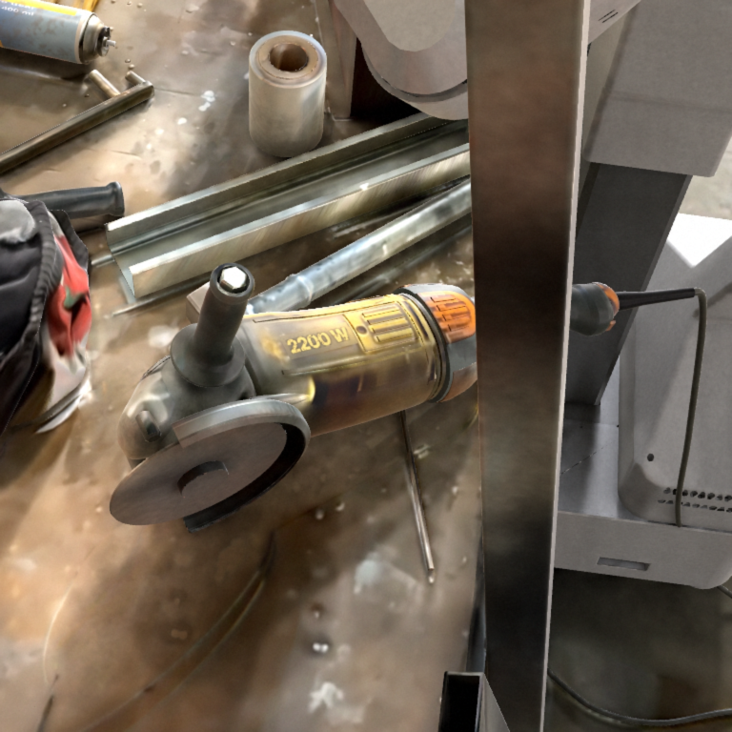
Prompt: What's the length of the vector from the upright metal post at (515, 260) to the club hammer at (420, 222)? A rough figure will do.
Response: 2 ft

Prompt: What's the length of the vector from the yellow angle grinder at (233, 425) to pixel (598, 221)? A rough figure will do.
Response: 3 ft

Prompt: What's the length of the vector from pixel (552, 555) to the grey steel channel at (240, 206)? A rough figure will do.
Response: 2 ft

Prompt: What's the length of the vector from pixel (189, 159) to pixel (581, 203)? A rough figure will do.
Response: 2 ft

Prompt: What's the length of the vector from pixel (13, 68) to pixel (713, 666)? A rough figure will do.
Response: 4 ft

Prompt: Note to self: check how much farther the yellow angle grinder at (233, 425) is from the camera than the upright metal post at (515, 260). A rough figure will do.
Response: 1 ft

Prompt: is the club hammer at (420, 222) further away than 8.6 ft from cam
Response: no

